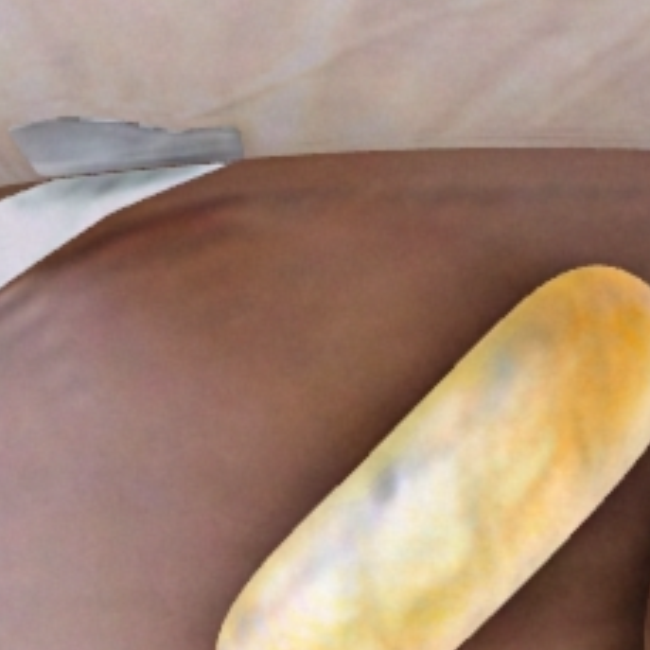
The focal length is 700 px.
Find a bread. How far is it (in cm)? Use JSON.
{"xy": [322, 617], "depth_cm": 9.9}
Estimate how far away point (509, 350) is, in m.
0.105
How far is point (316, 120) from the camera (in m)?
0.114
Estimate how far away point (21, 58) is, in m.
0.080
